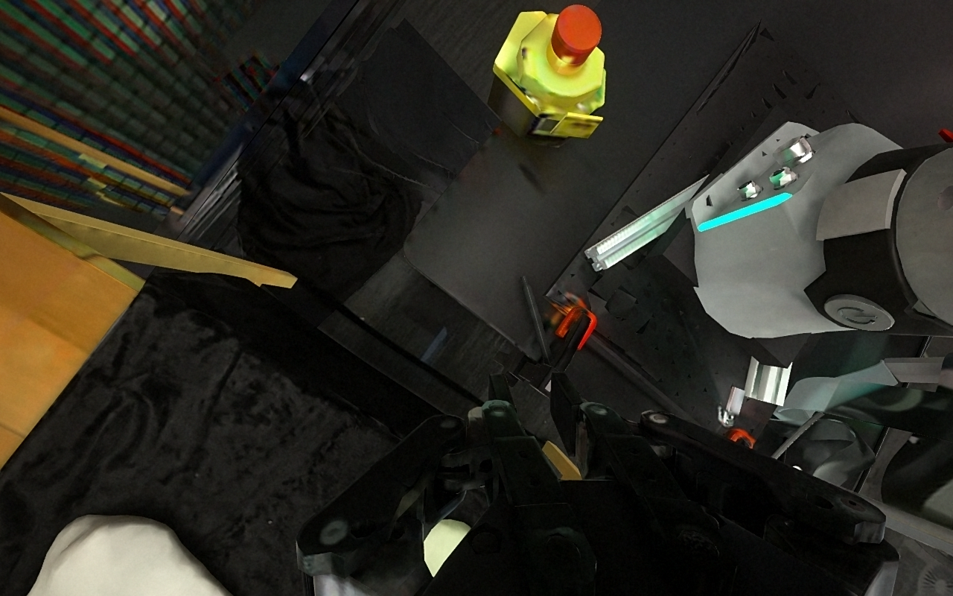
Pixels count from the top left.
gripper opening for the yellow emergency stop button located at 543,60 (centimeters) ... 10.2
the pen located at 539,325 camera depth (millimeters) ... 361
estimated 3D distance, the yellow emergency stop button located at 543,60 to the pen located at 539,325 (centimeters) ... 24.6
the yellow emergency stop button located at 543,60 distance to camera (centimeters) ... 30.5
